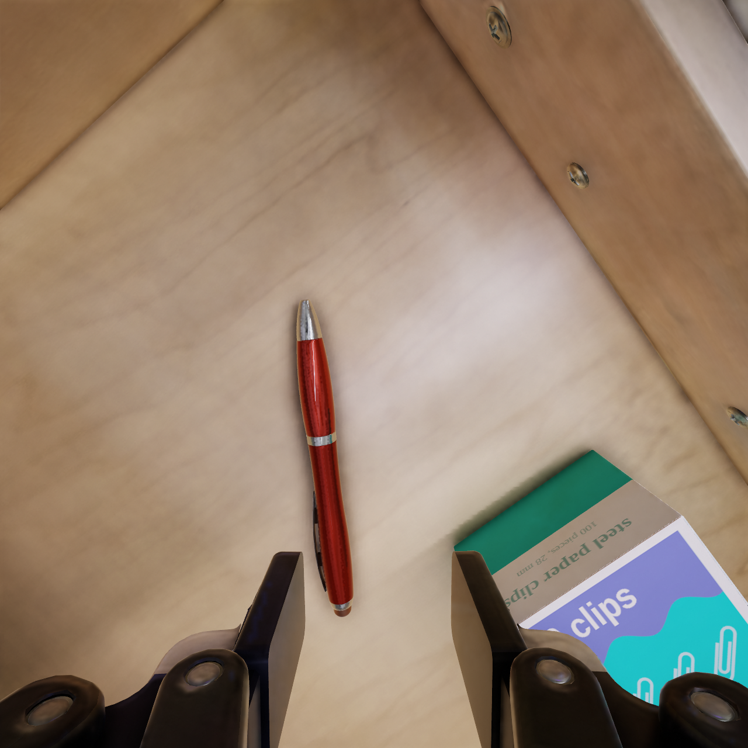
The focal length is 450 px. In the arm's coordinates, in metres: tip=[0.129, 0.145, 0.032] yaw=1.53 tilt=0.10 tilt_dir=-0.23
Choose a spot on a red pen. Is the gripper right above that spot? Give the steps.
Red pen: pixel (332, 500)
Where the gripper would land: (379, 464)
Error right in the picture: about -0.019 m
Error up in the picture: about -0.011 m
Picture right, in the arm's axes = (cos(yaw), sin(yaw)) = (cos(1.53), sin(1.53)) = (0.041, 0.999)
Picture up, in the arm's axes = (-sin(yaw), cos(yaw)) = (-0.999, 0.041)
Move = error right * picture right + error up * picture up = -0.019 * (0.041, 0.999) + (-0.011) * (-0.999, 0.041) = (0.010, -0.019) m
Goal = tip + move = (0.129, 0.145) + (0.010, -0.019) = (0.139, 0.126) m
Distance to move = sqrt(0.010^2 + (-0.019)^2) = 0.021 m
Lined up (within 0.02 m)? 0.021 >= 0.02, so no
